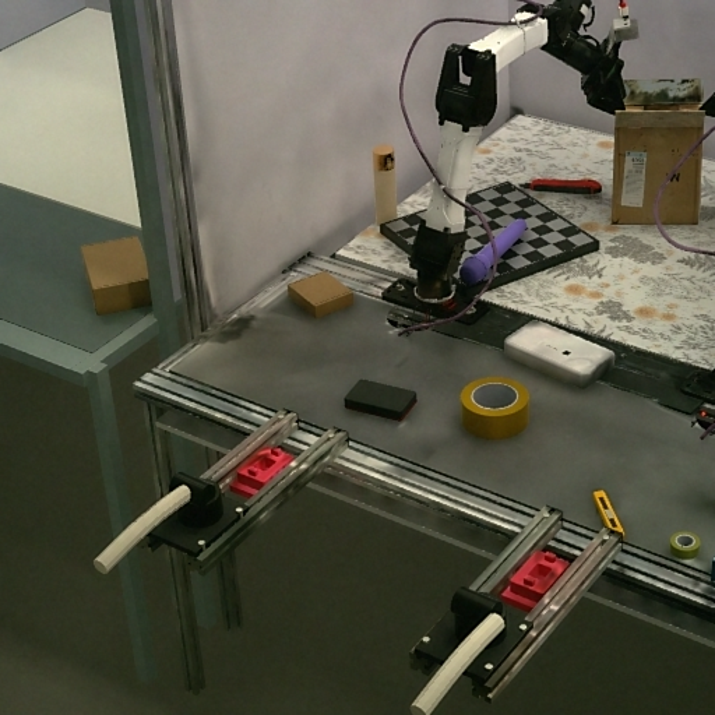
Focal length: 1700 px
> Estimate the camera's range to the flat cardboard box at [313, 300]. Use a full sentence.
Relative to the camera, the flat cardboard box at [313, 300] sits at a depth of 10.2 ft.
> Measure the tall cream cylinder at [383, 196] to the small cardboard box at [119, 289], straight line. Use a full sentence.
The actual distance between the tall cream cylinder at [383, 196] and the small cardboard box at [119, 289] is close to 1.8 ft.
> the depth at the purple cylinder at [472, 271]? Use a full sentence.
The photo places the purple cylinder at [472, 271] at a depth of 10.1 ft.
> What's the z-distance of the tall cream cylinder at [383, 196] from the camera? Use a full sentence.
The tall cream cylinder at [383, 196] is at a depth of 10.9 ft.
> distance camera the surface at [610, 63]
Use a full sentence.
The distance between the lens and the surface at [610, 63] is 10.6 ft.
> How far does the surface at [347, 317] lie from the point of view of this shot? Use a full sentence.
In this image, the depth of the surface at [347, 317] is roughly 10.2 ft.
> Taking the surface at [701, 570] as the reference, how far behind it is the white power bank at [555, 362] in depth? Use a full sentence.
From the camera, the white power bank at [555, 362] is more distant than the surface at [701, 570] by 1.4 ft.
> In terms of depth, which comes first from the camera: the surface at [430, 664] or the small cardboard box at [119, 289]? Use a full sentence.
The nearer to the camera, of the surface at [430, 664] and the small cardboard box at [119, 289], is the surface at [430, 664].
